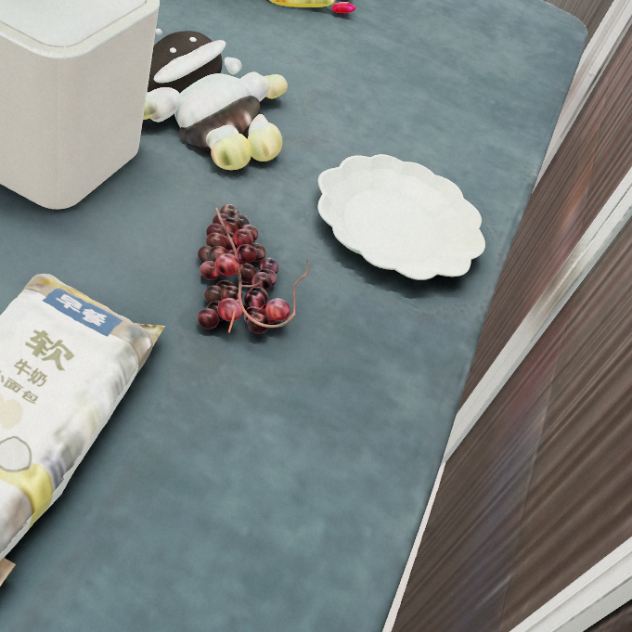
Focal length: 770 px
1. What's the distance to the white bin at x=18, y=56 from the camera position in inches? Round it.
Looks like 22 in.
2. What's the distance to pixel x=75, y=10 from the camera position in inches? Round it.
Looks like 23 in.
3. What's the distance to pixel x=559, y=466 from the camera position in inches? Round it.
Looks like 29 in.
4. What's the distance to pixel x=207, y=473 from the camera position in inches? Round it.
Looks like 22 in.
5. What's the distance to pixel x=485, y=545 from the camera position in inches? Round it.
Looks like 34 in.
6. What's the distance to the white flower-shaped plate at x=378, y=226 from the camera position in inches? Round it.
Looks like 30 in.
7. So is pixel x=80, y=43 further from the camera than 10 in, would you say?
Yes
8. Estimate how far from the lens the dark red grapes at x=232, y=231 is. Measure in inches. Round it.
I'd estimate 27 in.
